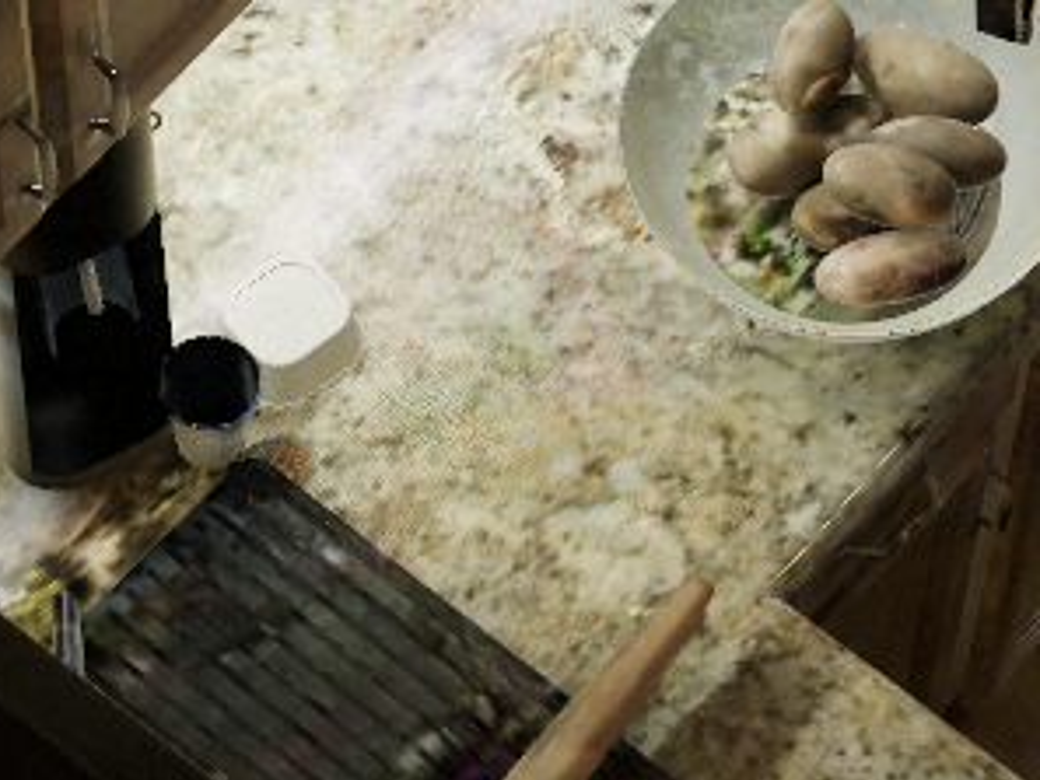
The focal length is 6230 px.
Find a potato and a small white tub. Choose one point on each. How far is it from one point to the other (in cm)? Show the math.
Potato: pixel (838, 274), depth ≈ 394.6 cm
Small white tub: pixel (323, 313), depth ≈ 396.4 cm
Difference in the image plane ≈ 32.6 cm
Depth difference = 396.4 - 394.6 = 1.8 cm
Distance = √(difference in the image plane² + depth difference²) = √(32.6² + 1.8²) = 32.6 cm
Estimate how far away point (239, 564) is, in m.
3.918
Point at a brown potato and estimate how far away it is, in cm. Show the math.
Location: (870, 183)
Edge pixels: (825, 164), (955, 207)
Apparent span = √((955 - 825)² + (207 - 164)²) = 137 px
Physical span ≈ 8.7 cm
Distance = focal length × physical span / apparent span = 6230 × 8.7 / 137 = 395.6 cm
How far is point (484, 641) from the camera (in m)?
3.889
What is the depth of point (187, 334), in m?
4.007
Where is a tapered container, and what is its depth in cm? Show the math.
Location: (211, 428)
Edge pixels: (161, 402), (259, 402)
Apparent span = 259 - 161 = 98 px
Physical span ≈ 6.1 cm
Distance = focal length × physical span / apparent span = 6230 × 6.1 / 98 = 387.8 cm
